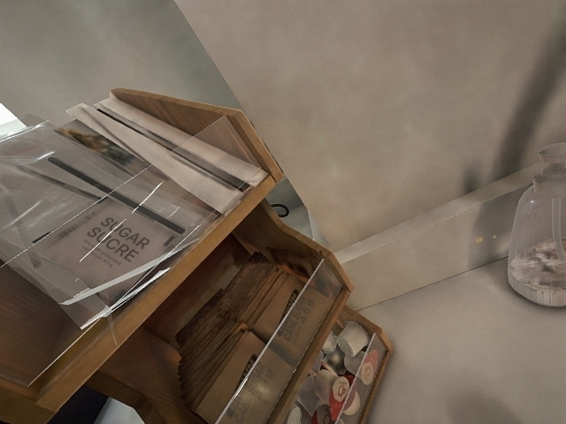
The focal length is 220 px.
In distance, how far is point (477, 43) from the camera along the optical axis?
20.2 cm

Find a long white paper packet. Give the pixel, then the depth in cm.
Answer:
[113,127], 19.3 cm

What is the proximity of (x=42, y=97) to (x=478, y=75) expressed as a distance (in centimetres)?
94.7

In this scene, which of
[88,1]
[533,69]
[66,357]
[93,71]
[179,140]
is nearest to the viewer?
[66,357]

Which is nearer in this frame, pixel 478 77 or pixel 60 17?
pixel 478 77

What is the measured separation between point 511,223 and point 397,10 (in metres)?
0.27

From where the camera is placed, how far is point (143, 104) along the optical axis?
203 mm

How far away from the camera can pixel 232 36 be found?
0.653 feet

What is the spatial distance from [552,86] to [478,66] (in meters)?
0.08

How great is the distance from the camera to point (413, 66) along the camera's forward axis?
21.0 cm

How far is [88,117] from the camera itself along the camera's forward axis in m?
0.20

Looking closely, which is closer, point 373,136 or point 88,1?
point 373,136

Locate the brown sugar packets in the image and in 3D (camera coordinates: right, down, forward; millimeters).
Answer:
(195, 376), at (-70, 133, 179)

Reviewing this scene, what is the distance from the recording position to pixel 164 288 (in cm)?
11.5

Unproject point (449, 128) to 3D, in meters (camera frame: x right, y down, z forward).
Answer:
(0.178, -0.089, 0.237)

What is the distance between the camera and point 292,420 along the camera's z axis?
9.21 inches

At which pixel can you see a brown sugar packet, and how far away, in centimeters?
(241, 340), 18.3 centimeters

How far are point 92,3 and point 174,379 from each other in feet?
2.56

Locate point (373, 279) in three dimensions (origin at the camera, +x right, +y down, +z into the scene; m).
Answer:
(0.127, 0.095, 0.311)

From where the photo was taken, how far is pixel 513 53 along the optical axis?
0.673 ft
